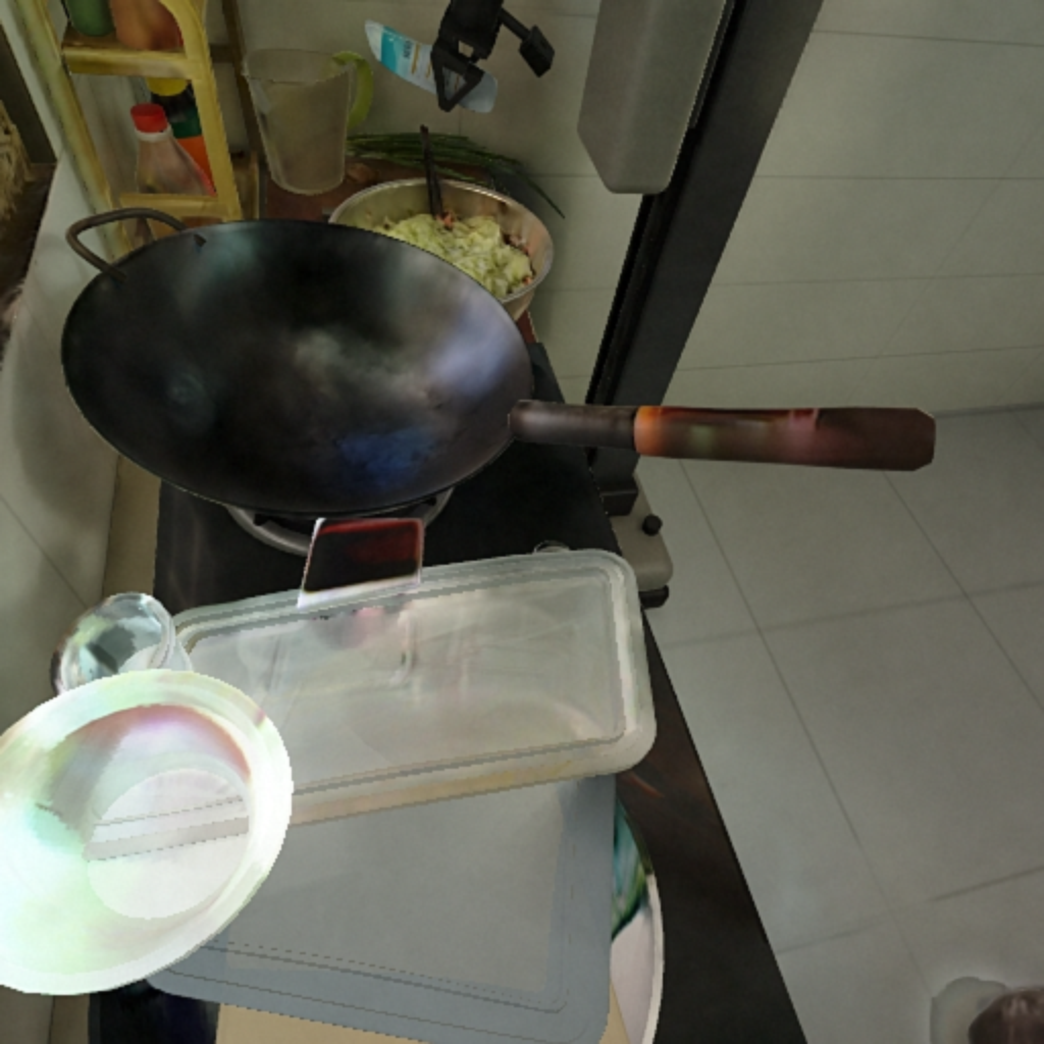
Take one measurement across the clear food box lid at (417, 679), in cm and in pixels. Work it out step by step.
Actual size ≈ 13.8 cm
Opposite edges: (389, 518), (439, 800)
Size in the image = sqrt((439 - 389)^2 + (800 - 518)^2) = 286 px
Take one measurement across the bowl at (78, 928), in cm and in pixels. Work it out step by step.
Actual size ≈ 10.0 cm
Opposite edges: (146, 671), (146, 978)
Size in the image = 978 - 671 = 307 px
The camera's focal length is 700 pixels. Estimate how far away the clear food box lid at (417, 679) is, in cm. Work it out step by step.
Distance from the camera = focal length * actual size / size in the image = 700 * 13.8 / 286 = 33.8 cm
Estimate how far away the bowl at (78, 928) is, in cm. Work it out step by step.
Distance from the camera = focal length * actual size / size in the image = 700 * 10.0 / 307 = 22.8 cm
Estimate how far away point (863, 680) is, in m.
1.598
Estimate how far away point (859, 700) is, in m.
1.565
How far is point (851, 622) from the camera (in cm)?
168.6
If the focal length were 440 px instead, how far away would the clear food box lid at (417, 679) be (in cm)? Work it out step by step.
Distance from the camera = focal length * actual size / size in the image = 440 * 13.8 / 286 = 21.2 cm
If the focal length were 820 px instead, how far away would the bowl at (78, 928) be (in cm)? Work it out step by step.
Distance from the camera = focal length * actual size / size in the image = 820 * 10.0 / 307 = 26.7 cm
